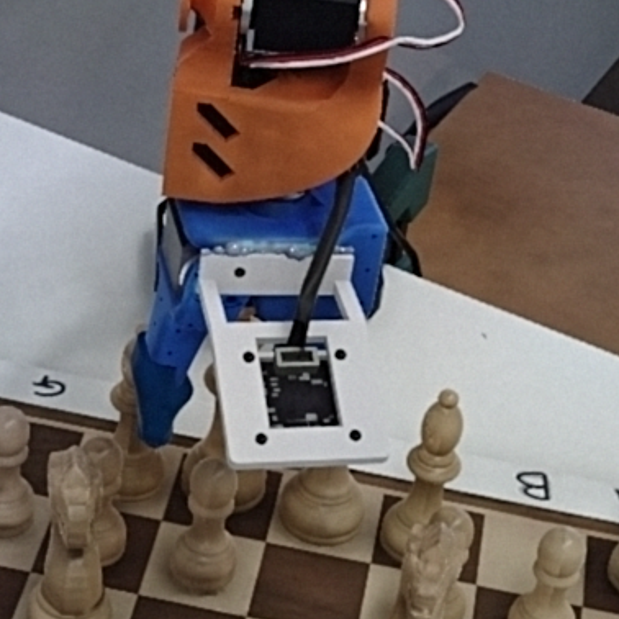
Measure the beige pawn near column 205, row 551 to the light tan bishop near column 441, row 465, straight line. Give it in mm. 90 millimeters
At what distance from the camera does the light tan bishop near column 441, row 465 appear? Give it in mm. 701 millimeters
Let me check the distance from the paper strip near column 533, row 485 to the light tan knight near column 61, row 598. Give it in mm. 208 millimeters
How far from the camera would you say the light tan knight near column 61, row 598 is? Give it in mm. 651 millimeters
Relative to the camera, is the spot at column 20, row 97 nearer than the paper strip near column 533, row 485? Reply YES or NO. NO
